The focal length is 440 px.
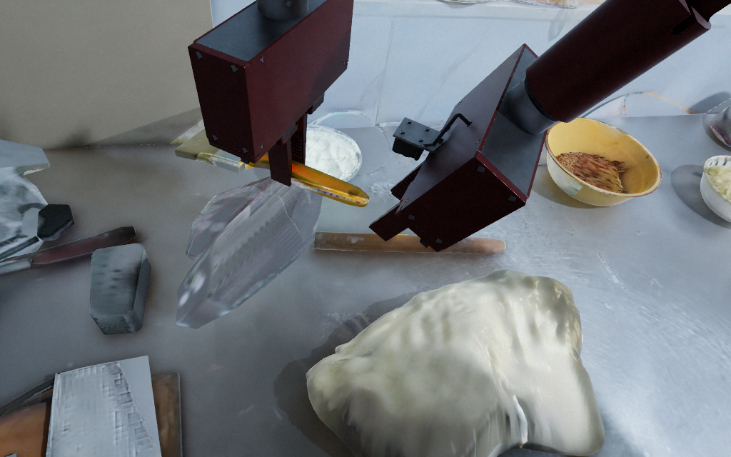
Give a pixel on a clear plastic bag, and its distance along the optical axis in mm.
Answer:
(227, 233), 601 mm

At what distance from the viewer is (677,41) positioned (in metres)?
0.23

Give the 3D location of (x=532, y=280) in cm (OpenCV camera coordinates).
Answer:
(21.3, 6.7, 56.6)

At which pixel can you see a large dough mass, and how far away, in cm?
(501,348), 50.3 cm

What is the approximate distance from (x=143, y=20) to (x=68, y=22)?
94mm

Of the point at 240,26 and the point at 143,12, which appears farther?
the point at 143,12

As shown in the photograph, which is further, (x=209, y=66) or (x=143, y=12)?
(x=143, y=12)

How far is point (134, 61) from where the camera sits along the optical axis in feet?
2.15

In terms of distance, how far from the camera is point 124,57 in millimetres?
648

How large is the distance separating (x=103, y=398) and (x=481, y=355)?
1.368 ft

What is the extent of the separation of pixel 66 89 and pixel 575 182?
841 mm

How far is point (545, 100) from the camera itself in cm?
27.6

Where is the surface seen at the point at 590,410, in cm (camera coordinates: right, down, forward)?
(26.2, 21.2, 51.8)

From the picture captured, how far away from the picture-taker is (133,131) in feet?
2.45

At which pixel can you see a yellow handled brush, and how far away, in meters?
[337, 186], 0.442 meters

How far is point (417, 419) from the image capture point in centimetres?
45.4

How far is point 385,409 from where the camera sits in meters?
0.45

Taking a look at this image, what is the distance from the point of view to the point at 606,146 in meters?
0.91

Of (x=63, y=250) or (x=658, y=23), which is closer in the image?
(x=658, y=23)

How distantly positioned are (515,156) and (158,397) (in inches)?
18.44
